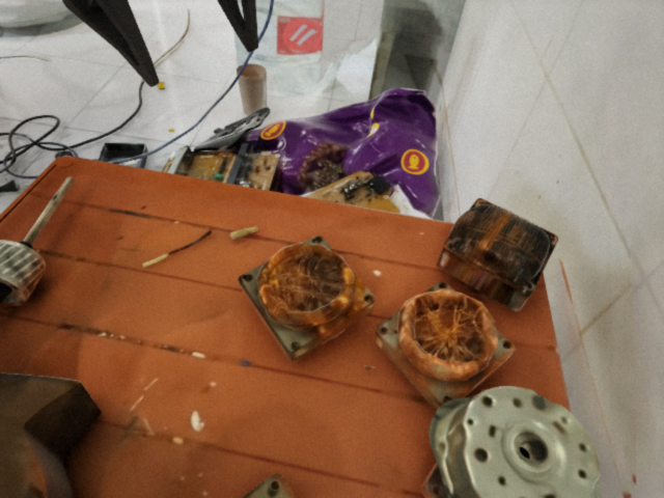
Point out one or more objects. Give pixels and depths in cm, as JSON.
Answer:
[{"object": "dark coil block", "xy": [506, 260], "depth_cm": 33.7}, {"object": "copper stator coil", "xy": [303, 282], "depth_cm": 31.7}]

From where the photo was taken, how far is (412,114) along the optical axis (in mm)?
1027

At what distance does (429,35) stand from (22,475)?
1.184 m

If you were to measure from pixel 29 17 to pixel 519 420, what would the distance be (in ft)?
5.790

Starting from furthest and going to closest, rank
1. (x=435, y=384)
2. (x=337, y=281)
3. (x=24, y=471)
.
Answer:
(x=337, y=281)
(x=435, y=384)
(x=24, y=471)

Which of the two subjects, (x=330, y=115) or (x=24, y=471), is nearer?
(x=24, y=471)

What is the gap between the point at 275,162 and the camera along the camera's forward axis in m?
0.915

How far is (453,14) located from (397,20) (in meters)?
0.137

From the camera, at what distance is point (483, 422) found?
23.6 cm

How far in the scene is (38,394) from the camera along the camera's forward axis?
0.238 metres

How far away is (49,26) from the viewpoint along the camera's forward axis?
1.409 m

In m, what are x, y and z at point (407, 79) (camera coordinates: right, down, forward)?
(0.210, -0.474, 1.201)

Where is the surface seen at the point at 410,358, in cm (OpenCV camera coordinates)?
(5.2, 7.3, 28.7)

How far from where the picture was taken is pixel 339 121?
1.064 m

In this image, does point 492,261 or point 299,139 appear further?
point 299,139

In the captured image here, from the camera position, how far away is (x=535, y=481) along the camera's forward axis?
217 mm

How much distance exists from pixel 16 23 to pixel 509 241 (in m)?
1.681

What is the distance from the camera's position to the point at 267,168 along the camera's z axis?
909 mm
